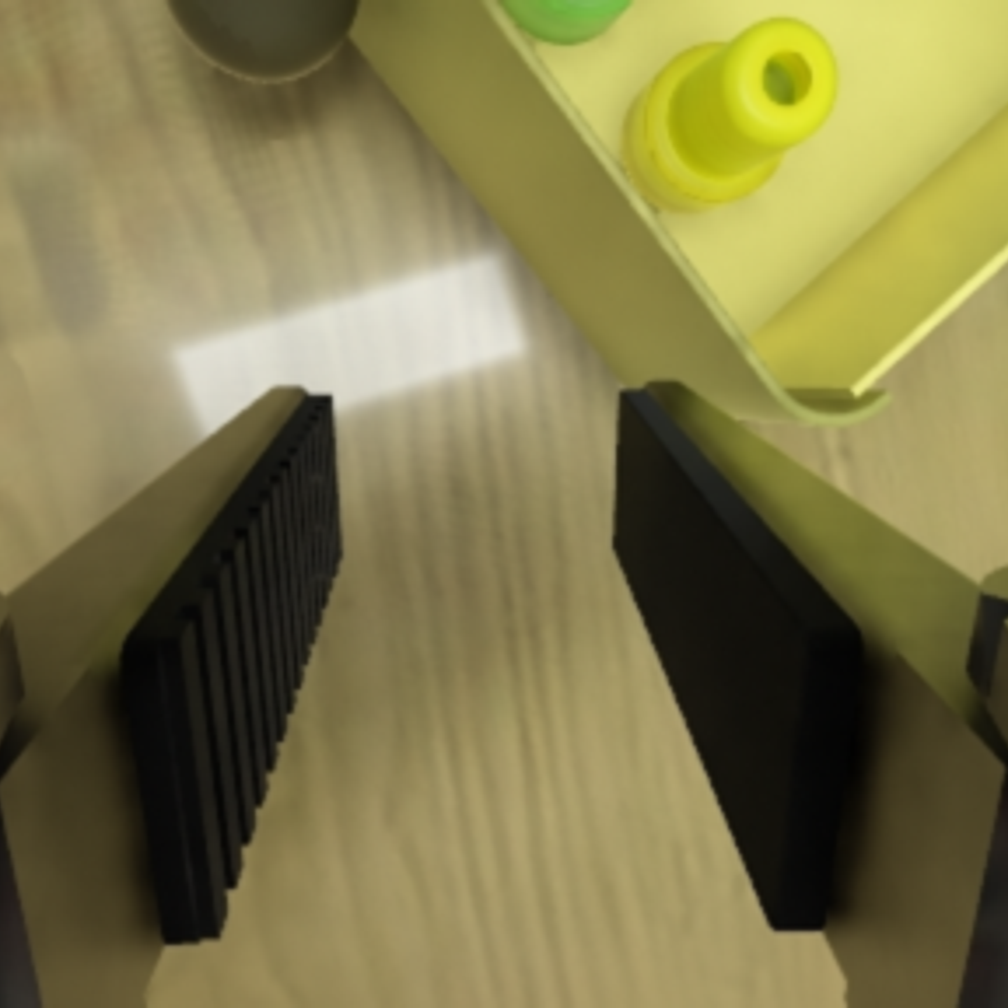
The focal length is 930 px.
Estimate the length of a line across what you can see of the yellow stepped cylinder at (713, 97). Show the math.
Real size ≈ 2.6 cm
Opposite edges: (672, 56), (780, 164)
Size in the image = √((780 - 672)² + (164 - 56)²) = 153 px
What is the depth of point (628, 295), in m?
0.140
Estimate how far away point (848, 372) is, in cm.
13.0
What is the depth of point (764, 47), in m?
0.134
